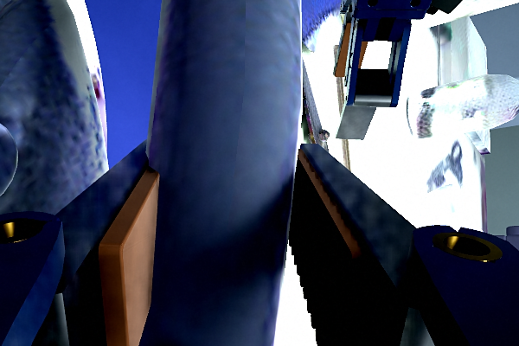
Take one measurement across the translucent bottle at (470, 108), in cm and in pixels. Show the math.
Physical size ≈ 8.1 cm
Edges: (465, 78), (474, 131)
Apparent size = √((474 − 465)² + (131 − 78)²) = 54 px
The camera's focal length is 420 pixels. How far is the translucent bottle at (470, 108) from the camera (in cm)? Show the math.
Depth = focal length × physical size ÷ apparent size = 420 × 8.1 ÷ 54 = 63.0 cm
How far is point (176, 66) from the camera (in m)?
0.083
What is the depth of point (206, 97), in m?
0.077
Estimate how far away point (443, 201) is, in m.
0.727
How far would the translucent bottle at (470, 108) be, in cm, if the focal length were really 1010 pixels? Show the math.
Depth = focal length × physical size ÷ apparent size = 1010 × 8.1 ÷ 54 = 151.5 cm
